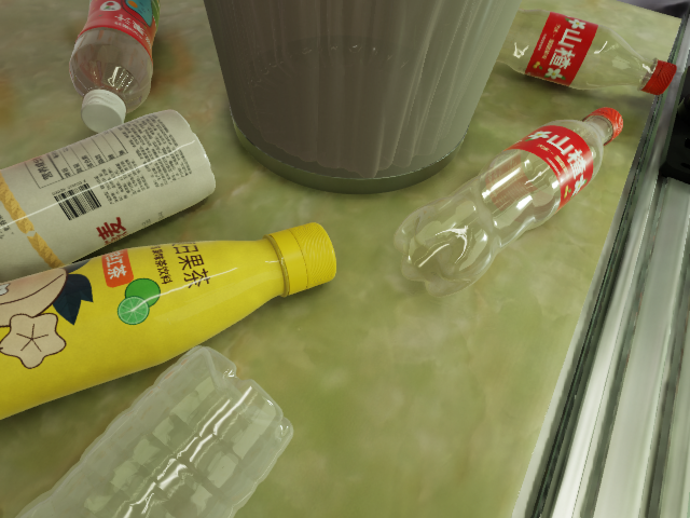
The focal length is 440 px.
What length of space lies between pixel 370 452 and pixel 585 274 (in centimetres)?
20.1

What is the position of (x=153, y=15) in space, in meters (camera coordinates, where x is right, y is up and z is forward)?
(-0.189, 0.240, 0.431)

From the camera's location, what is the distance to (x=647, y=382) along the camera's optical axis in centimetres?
26.8

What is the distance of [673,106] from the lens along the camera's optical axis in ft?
1.476

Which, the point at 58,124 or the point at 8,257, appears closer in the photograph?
the point at 8,257

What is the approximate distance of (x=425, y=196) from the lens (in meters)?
0.352

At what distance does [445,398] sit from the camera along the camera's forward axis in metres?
0.255

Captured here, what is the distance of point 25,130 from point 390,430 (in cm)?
38.4

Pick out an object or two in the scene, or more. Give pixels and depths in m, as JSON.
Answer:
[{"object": "clear plastic bottle", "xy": [542, 41], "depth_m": 0.424}, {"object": "yellow plastic bottle", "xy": [116, 338], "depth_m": 0.211}]

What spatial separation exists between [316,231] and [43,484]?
0.632 feet

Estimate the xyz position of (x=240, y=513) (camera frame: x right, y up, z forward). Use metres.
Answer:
(-0.051, -0.125, 0.216)

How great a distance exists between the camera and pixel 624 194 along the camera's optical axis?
1.301ft

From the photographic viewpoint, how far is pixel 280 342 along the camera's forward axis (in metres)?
0.270

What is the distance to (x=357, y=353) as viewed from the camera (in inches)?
10.59

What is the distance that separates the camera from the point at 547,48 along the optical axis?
425mm

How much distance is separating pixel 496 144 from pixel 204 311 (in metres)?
0.300

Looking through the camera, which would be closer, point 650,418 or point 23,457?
point 23,457

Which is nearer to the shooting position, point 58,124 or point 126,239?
point 126,239
